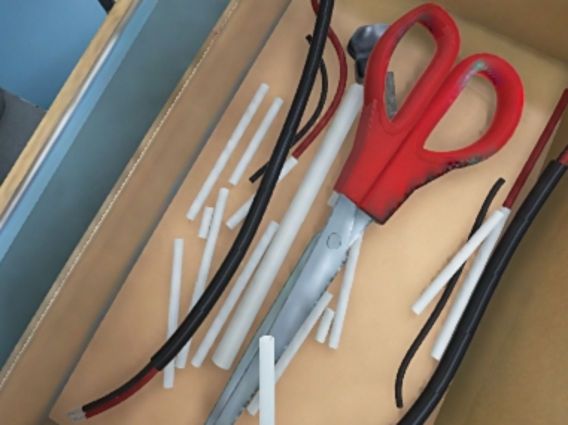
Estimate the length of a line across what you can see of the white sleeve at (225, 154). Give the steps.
True size ~ 6.0 cm
Edges: (189, 219), (265, 85)
Apparent size = sqrt((265 - 189)**2 + (219 - 85)**2) = 154 px
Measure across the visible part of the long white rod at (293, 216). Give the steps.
True size ~ 11.5 cm
Edges: (218, 366), (360, 85)
Apparent size = sqrt((360 - 218)**2 + (366 - 85)**2) = 315 px
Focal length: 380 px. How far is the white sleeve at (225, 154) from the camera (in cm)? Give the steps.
Distance from the camera = focal length * true size / apparent size = 380 * 6.0 / 154 = 14.8 cm
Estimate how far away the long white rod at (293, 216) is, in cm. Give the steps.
Distance from the camera = focal length * true size / apparent size = 380 * 11.5 / 315 = 13.9 cm
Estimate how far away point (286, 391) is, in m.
0.136
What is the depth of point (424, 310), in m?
0.141
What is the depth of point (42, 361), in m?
0.103
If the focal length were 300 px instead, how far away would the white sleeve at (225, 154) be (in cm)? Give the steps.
Distance from the camera = focal length * true size / apparent size = 300 * 6.0 / 154 = 11.7 cm
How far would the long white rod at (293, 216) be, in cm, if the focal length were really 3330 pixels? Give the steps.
Distance from the camera = focal length * true size / apparent size = 3330 * 11.5 / 315 = 121.6 cm
